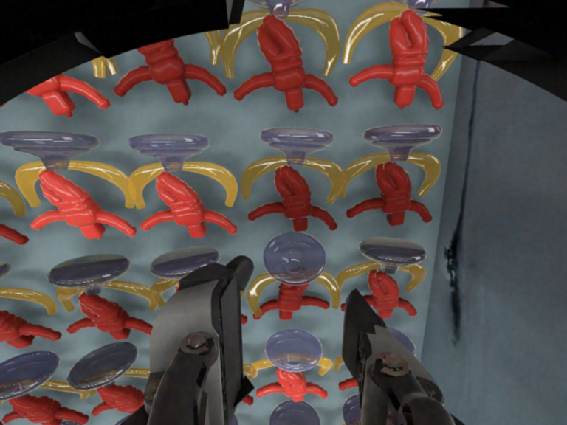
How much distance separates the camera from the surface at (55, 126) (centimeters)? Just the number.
14.7
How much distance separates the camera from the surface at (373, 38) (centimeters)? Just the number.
14.6
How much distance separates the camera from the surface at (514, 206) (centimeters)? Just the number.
12.8
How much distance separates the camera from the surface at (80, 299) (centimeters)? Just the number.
15.3
